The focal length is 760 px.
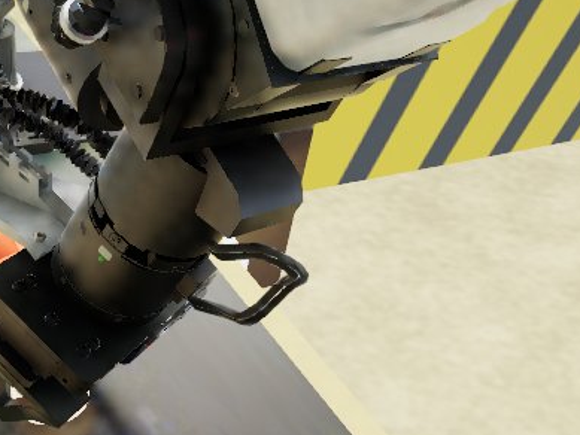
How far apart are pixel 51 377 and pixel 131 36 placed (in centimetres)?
17.5

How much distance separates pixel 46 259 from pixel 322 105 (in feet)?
0.466

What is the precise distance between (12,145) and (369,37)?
0.717 feet

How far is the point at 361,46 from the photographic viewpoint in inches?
7.47

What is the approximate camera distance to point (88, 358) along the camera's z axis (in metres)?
0.312

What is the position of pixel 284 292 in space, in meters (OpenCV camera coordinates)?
(-0.003, 0.029, 0.286)

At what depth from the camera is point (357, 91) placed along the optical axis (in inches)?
10.13

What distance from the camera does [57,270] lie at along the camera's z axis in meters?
0.324

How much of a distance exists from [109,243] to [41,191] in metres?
0.067

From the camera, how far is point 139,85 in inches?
8.58

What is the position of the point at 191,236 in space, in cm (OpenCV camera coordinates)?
(-3.7, 0.7, 28.6)

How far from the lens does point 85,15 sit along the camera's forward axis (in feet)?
0.678

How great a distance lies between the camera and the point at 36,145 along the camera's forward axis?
61.4 centimetres

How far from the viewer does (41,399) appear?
318 millimetres

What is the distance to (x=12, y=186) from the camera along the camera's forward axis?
347 millimetres

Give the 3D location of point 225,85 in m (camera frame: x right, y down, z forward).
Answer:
(-0.018, -0.036, 0.210)

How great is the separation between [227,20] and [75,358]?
169mm
